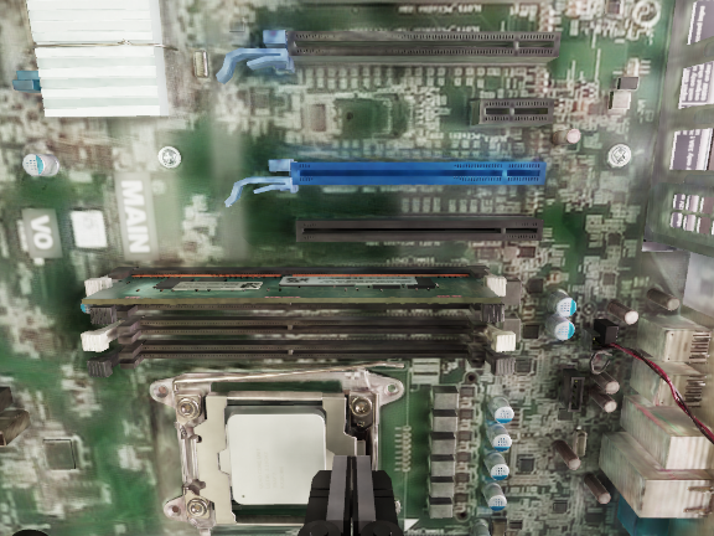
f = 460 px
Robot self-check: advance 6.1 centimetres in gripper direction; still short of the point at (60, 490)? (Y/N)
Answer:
N
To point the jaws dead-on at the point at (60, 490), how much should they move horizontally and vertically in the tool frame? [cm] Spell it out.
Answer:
thirteen centimetres to the left, then two centimetres down
